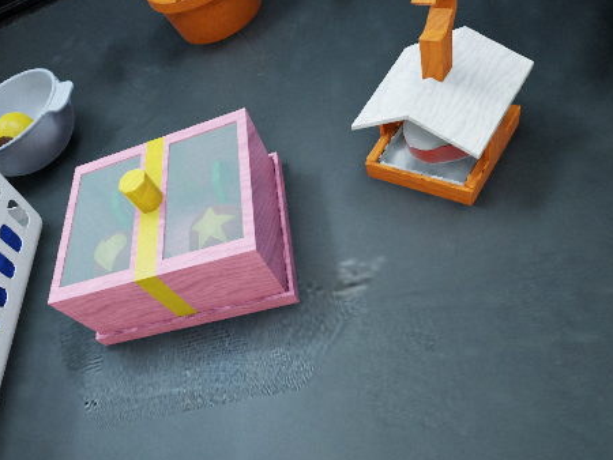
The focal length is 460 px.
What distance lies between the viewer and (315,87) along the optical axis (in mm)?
400

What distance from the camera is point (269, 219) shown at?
291 mm

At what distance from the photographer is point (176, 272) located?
25.1cm

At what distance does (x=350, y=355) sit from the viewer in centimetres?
26.3

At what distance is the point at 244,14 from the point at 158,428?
1.313ft

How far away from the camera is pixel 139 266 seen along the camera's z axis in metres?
0.258

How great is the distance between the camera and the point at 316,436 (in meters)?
0.243

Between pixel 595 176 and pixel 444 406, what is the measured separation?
0.532 feet

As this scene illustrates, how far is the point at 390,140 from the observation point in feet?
1.075

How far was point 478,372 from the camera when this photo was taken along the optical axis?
242 mm

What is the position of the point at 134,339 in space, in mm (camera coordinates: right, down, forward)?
(-122, 78, 308)

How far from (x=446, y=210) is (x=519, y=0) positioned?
7.94 inches

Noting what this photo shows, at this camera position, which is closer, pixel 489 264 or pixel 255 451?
pixel 255 451

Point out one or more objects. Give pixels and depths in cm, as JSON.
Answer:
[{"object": "pink wooden box", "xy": [234, 310], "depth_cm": 29.0}, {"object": "small house-shaped box", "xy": [481, 91], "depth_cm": 27.0}, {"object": "tree", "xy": [206, 7], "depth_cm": 44.6}, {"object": "yellow apple", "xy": [2, 125], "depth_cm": 42.0}, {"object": "pink box lid", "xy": [131, 263], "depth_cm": 26.1}]

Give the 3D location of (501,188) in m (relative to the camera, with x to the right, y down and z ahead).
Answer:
(0.119, -0.025, 0.298)

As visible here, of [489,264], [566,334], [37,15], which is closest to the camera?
[566,334]

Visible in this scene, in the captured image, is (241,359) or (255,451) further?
(241,359)

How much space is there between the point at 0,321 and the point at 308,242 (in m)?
0.240
